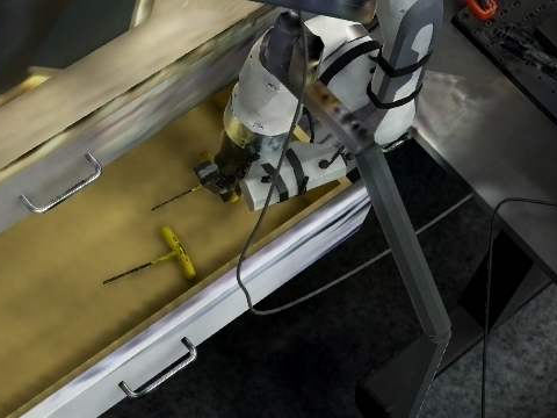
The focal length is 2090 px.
Query: Please report the distance between the lens and point (69, 345). A rough figure will do.
Result: 2.6 m
Query: How far is point (245, 403) to point (69, 345)? A rough figure will do.
Result: 0.7 m
Query: Estimate the true distance between point (421, 398) and point (253, 275). A rough figure will do.
Result: 0.3 m
Query: Order point (245, 403) and point (476, 128) by distance to the camera: which is closest?
Result: Point (476, 128)
Query: How far from point (476, 128) is point (40, 81)? A rough figure will do.
Result: 0.6 m
Query: What distance separates point (84, 201) from the camera? A rough figure will do.
Result: 2.7 m
Query: How far away does point (421, 398) sit from the point where this was shot? A rough figure will do.
Result: 2.4 m
